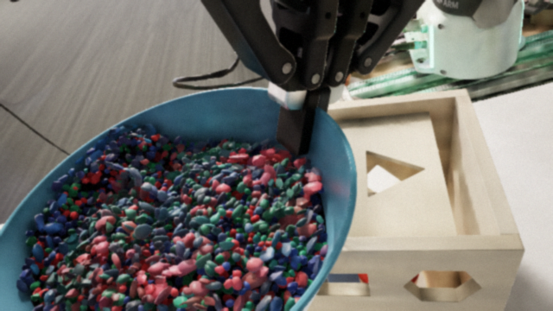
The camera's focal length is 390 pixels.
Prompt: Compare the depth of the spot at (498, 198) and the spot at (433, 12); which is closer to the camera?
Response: the spot at (498, 198)

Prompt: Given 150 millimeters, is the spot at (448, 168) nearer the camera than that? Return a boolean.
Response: false

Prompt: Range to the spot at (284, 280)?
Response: 162 millimeters

